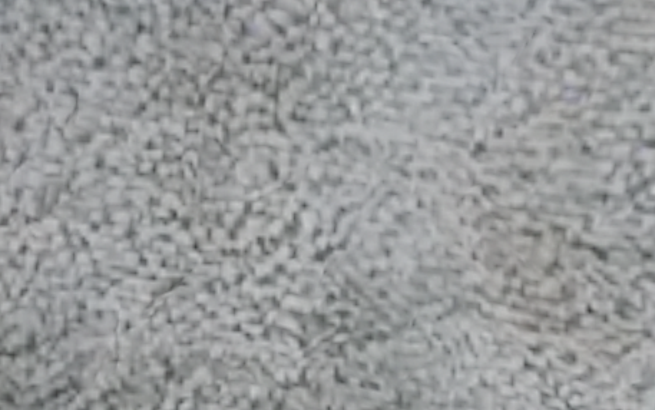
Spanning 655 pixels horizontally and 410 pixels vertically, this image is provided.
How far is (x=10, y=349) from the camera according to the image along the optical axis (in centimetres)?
19.2

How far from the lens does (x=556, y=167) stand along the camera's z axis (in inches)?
7.49

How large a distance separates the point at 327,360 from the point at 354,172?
28 millimetres

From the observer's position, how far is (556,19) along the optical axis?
0.184m

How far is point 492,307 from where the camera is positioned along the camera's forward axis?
19.6 cm

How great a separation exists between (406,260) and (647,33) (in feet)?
0.159

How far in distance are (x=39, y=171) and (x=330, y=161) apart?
0.044 meters

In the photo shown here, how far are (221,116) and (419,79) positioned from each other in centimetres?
3.0

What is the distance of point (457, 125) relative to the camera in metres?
0.191

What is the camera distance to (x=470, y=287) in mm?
196

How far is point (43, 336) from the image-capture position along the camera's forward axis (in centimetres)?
19.2

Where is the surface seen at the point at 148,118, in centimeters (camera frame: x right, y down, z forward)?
(-2.7, -1.3, 19.3)

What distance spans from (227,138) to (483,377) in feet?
0.174

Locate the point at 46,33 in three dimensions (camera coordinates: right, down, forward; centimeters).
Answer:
(-4.1, -2.5, 19.0)

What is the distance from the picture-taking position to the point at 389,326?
0.635 ft

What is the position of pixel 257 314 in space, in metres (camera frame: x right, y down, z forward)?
(-0.011, 0.016, 0.193)

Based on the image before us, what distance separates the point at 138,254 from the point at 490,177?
0.054 metres

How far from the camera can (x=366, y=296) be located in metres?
0.193
